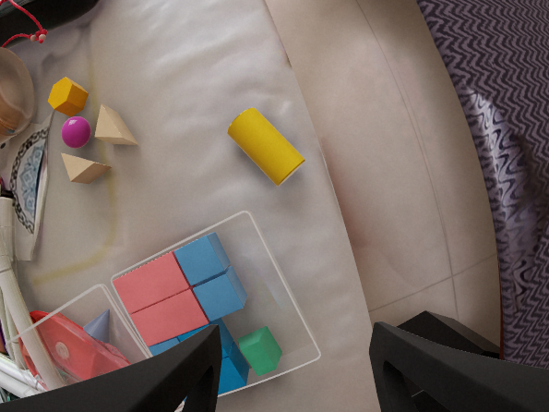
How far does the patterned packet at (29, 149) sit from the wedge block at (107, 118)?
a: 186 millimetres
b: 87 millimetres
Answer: b
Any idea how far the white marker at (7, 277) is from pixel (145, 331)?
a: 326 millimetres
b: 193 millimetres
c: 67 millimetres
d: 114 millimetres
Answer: d
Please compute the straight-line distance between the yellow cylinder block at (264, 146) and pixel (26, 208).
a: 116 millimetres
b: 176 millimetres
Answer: b
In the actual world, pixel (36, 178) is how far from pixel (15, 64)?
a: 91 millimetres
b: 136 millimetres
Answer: a
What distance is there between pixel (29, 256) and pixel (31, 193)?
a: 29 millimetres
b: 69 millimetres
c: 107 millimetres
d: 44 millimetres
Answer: d
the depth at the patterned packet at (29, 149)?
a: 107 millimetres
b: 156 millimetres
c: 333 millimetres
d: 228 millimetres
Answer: b
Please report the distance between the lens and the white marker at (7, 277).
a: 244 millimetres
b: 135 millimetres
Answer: b
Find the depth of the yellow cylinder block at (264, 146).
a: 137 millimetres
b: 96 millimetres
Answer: a
